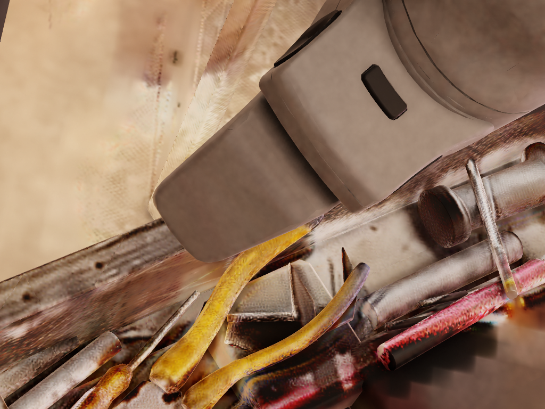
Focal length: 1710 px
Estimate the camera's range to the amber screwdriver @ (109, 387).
75.3 centimeters
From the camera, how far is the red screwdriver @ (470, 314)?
79.1 centimeters
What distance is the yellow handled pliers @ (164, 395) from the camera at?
75.4 centimeters
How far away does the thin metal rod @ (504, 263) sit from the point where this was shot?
80.7 centimeters
